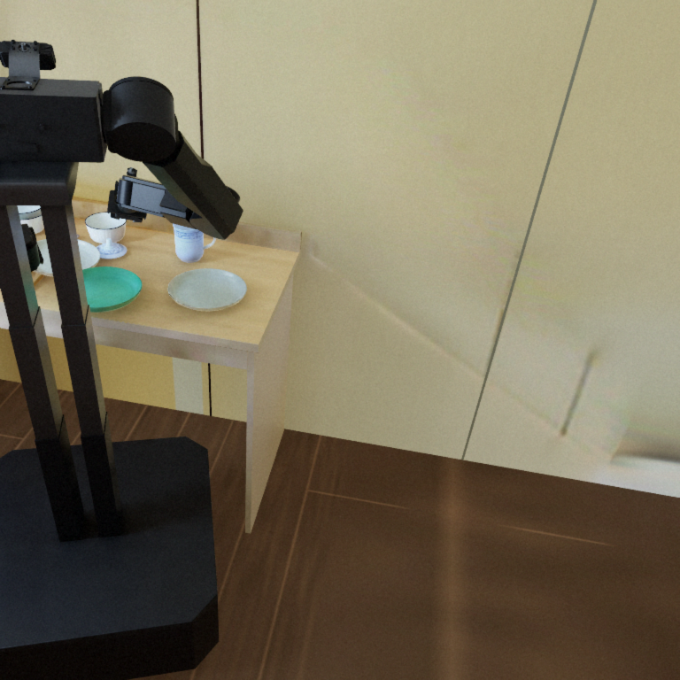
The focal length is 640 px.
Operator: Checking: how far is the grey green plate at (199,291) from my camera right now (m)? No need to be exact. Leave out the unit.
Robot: 1.7
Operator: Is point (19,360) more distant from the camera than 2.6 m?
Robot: no
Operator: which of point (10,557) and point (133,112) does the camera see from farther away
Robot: point (10,557)
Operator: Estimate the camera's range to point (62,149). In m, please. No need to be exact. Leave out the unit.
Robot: 1.1
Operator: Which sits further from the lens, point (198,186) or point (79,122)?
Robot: point (198,186)
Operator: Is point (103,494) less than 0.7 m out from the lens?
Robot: no
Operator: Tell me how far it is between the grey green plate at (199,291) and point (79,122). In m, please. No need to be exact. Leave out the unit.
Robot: 0.6
